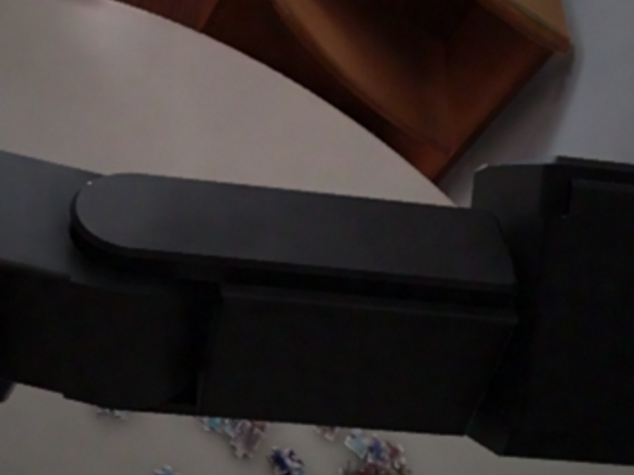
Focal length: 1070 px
The surface at (311,156) has a depth from the camera of eighty-eight centimetres.
From the viewpoint of this photo, the surface at (288,395) is thirty-seven centimetres away.
As far as I can tell, the surface at (625,47) is one hundred sixty-three centimetres from the camera.
Along the camera's viewing axis, the surface at (27,77) is seventy-five centimetres out.
